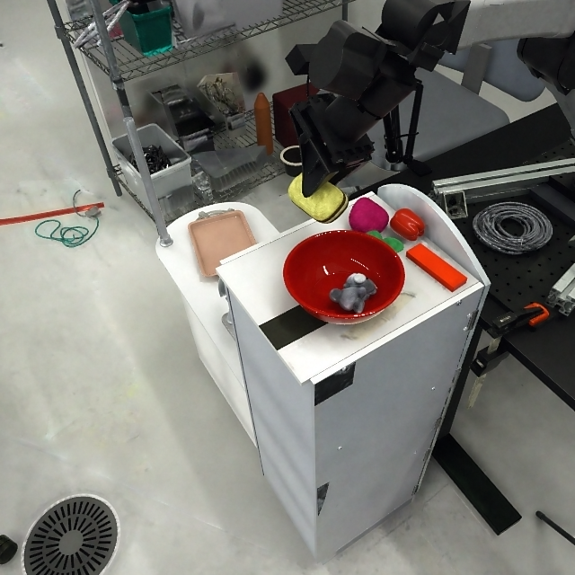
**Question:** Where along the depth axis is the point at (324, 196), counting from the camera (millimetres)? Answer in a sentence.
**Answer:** From the lens, the point at (324, 196) is about 738 millimeters away.

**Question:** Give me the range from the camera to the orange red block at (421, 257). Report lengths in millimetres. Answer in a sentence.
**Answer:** Seen from the camera, the orange red block at (421, 257) lies at a depth of 784 millimeters.

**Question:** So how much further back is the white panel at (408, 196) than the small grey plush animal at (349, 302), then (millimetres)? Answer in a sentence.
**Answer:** From the camera, the white panel at (408, 196) is more distant than the small grey plush animal at (349, 302) by 112 millimeters.

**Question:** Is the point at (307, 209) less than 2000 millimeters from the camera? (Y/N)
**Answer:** Y

